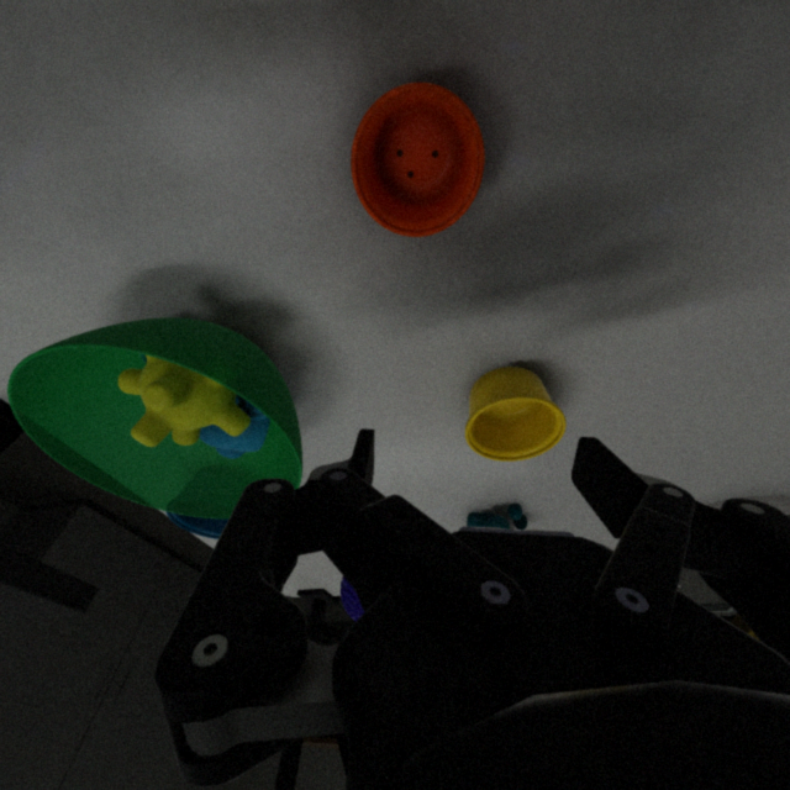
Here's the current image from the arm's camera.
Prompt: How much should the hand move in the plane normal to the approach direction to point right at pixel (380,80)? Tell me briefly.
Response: The gripper should go 0.041m left and 0.148m up.

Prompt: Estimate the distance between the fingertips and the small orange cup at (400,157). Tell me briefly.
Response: 0.134m in a straight line.

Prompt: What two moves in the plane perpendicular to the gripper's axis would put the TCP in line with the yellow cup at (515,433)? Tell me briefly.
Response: You'd move 0.053m right and 0.044m down.

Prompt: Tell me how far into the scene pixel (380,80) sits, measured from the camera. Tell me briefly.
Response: Around 0.154m.

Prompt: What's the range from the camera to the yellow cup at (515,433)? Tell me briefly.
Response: Estimated at 0.275m.

